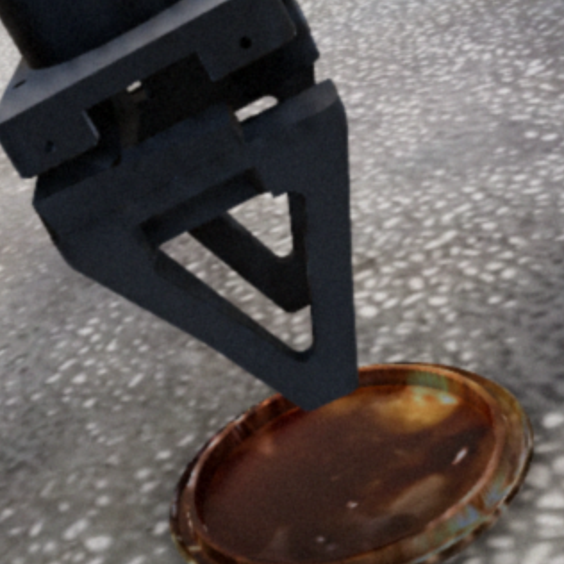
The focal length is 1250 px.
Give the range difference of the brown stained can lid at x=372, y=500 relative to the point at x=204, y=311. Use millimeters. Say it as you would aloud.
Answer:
Sixty-seven millimetres.
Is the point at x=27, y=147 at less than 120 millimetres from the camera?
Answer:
No.
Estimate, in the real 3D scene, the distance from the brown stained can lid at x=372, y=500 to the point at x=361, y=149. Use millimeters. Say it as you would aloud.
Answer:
Two hundred seventy-two millimetres.
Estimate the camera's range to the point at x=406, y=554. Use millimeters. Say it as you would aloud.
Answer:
Three hundred twenty-two millimetres.
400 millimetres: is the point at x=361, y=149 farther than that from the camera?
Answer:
Yes.
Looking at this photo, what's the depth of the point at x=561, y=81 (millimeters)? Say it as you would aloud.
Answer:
Five hundred ninety-one millimetres.
